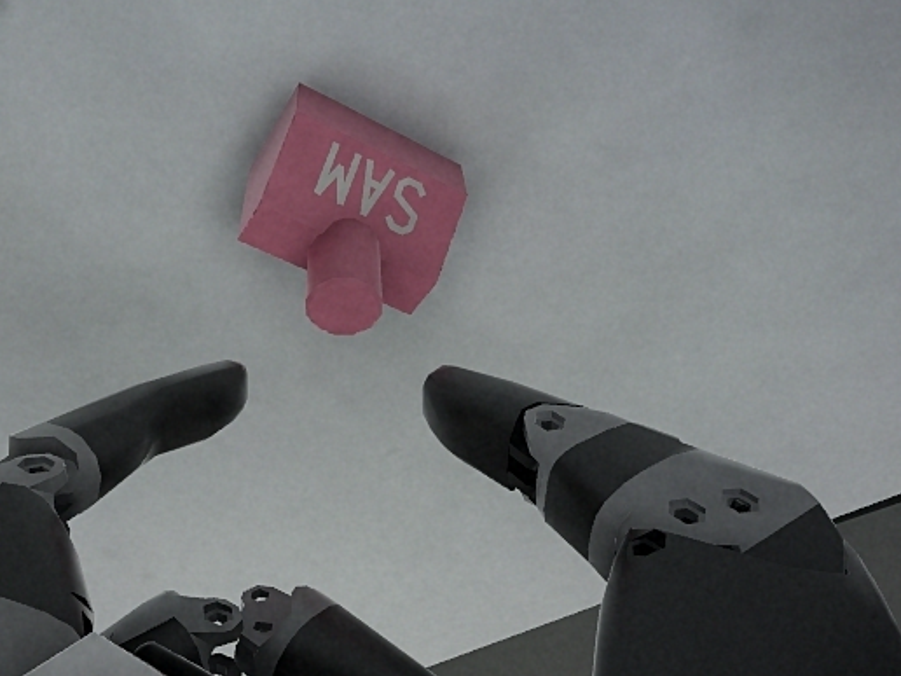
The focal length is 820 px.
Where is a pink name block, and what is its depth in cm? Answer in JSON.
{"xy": [320, 163], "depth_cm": 15.8}
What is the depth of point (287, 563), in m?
0.282
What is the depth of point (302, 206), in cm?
15.6
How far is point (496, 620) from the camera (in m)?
0.307
